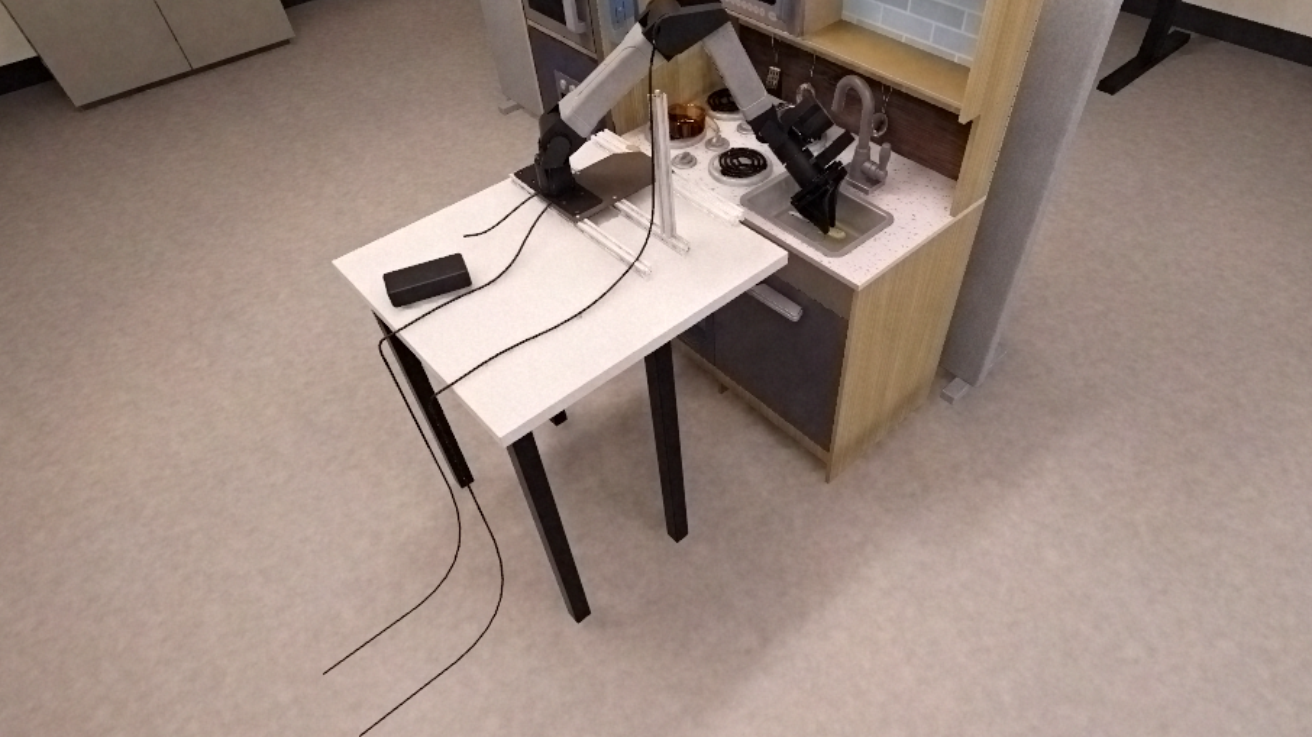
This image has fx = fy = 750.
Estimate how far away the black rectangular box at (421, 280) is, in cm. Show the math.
True size ≈ 12.9 cm
Edges: (386, 291), (467, 268)
Size in the image = √((467 - 386)² + (291 - 268)²) = 84 px
Distance from the camera = focal length × true size / size in the image = 750 × 12.9 / 84 = 115.2 cm
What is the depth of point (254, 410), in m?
1.947
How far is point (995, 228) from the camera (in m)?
1.590
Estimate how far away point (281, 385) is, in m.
2.003
